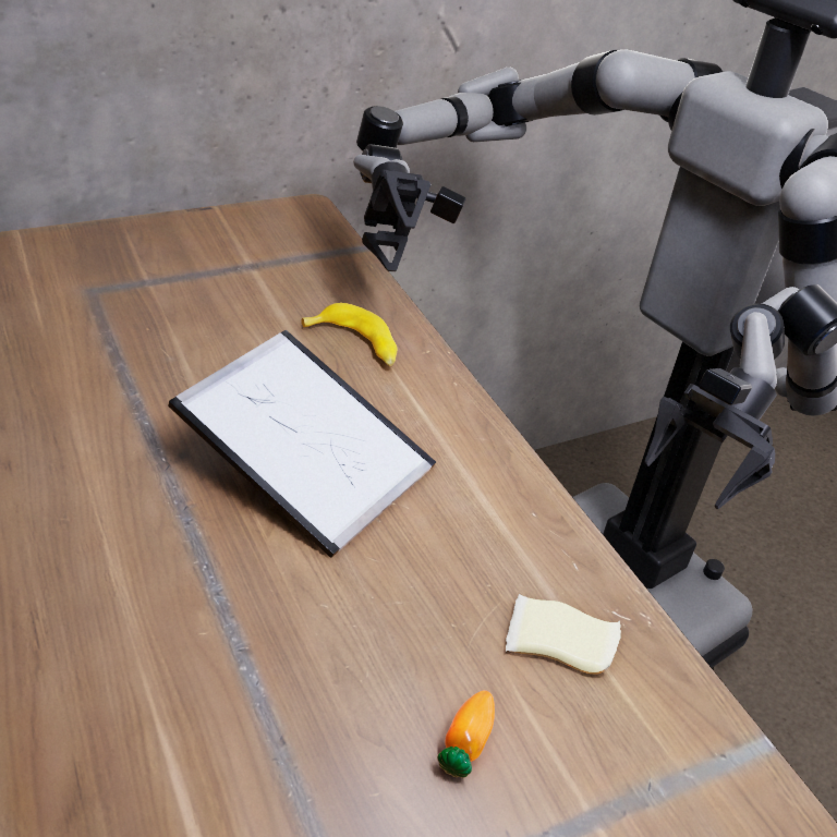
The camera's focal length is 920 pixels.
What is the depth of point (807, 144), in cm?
125.2
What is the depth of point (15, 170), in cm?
151.8
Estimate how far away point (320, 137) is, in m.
1.729
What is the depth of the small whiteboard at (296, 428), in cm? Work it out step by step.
Real size ≈ 27.8 cm
Endpoints: (227, 364), (384, 510)
Apparent size = sqrt((384 - 227)^2 + (510 - 364)^2) = 214 px
Distance from the camera = focal length * real size / apparent size = 920 * 27.8 / 214 = 119.5 cm
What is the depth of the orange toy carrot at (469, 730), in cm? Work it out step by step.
Real size ≈ 9.2 cm
Endpoints: (449, 774), (488, 691)
Apparent size = sqrt((488 - 449)^2 + (774 - 691)^2) = 92 px
Distance from the camera = focal length * real size / apparent size = 920 * 9.2 / 92 = 92.0 cm
